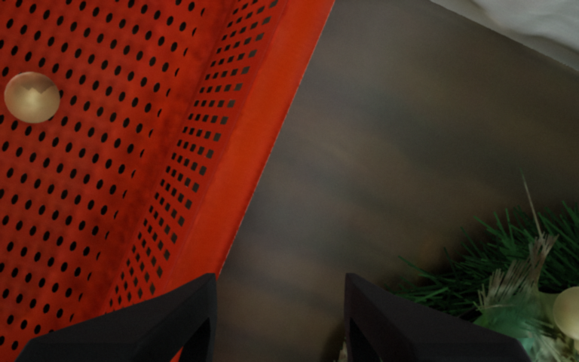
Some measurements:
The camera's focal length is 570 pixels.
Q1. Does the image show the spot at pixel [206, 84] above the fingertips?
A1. yes

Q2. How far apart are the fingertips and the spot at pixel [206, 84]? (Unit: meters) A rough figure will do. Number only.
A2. 0.14

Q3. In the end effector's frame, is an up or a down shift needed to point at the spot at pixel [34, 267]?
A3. down

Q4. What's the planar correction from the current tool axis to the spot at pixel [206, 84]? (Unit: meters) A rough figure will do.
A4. 0.04 left / 0.04 up

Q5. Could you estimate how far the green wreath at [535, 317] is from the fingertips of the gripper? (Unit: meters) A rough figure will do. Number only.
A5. 0.15

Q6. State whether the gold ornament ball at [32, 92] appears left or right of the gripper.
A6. left

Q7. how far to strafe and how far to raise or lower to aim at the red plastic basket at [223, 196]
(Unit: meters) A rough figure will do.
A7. 0.02 left / 0.01 up

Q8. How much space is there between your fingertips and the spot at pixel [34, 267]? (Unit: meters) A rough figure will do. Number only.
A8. 0.17

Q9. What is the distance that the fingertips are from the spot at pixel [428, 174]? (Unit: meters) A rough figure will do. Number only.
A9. 0.18

